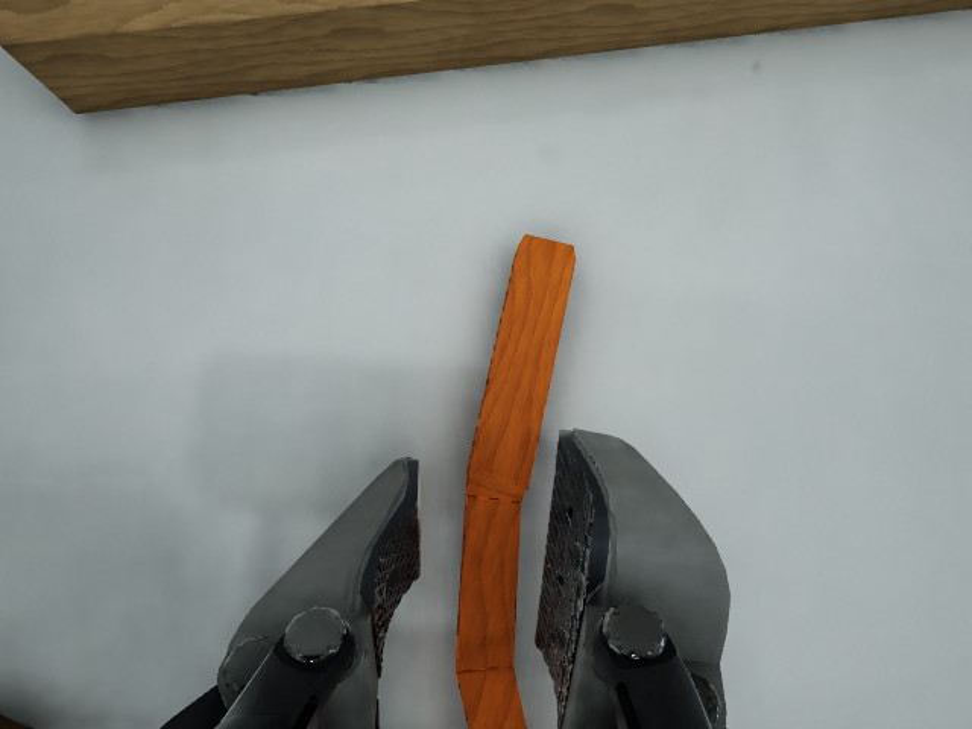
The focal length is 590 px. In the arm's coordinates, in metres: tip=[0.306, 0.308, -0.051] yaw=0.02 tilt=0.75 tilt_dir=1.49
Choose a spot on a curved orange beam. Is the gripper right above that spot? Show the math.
Curved orange beam: at (520, 430)
Going straight down, the gripper lands at: (485, 470)
Offset right in the image ≈ 0.008 m
Offset up in the image ≈ 0.010 m
Image right, in the arm's axes = (cos(yaw), sin(yaw)) = (cos(0.02), sin(0.02)) = (1.000, 0.020)
Image up, in the arm's axes = (-sin(yaw), cos(yaw)) = (-0.020, 1.000)
Move = offset right × image right + offset up × image up = 0.008 × (1.000, 0.020) + 0.010 × (-0.020, 1.000) = (0.008, 0.010) m
New position = tip + move = (0.306, 0.308) + (0.008, 0.010) = (0.314, 0.318) m
Distance to move = √(0.008² + 0.010²) = 0.013 m
Lined up (within 0.02 m)? 0.013 < 0.02, so yes
